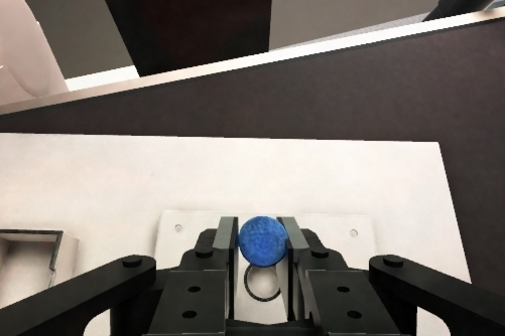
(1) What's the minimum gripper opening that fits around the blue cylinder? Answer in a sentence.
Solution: The physical width of the blue cylinder comes out to 1.5 cm.
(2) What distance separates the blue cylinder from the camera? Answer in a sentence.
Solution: The blue cylinder lies at roughly 11.8 cm from the camera.
